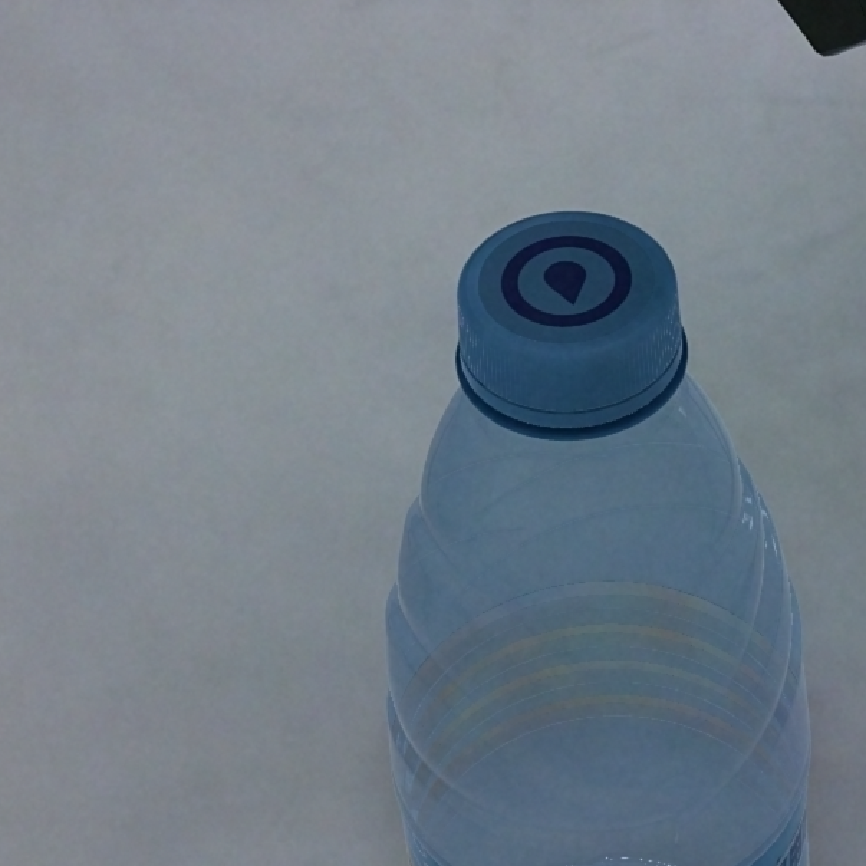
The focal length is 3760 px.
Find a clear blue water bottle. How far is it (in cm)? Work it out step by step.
Position in the image: (601, 570)
Endpoints: (384, 622), (801, 622)
Span in pixels = 801 - 384 = 417 px
True span ~ 6.2 cm
Depth = focal length * true span / span in pixels = 3760 * 6.2 / 417 = 55.9 cm
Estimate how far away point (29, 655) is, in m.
0.690
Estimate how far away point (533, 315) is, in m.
0.516
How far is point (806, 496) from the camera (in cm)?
71.3
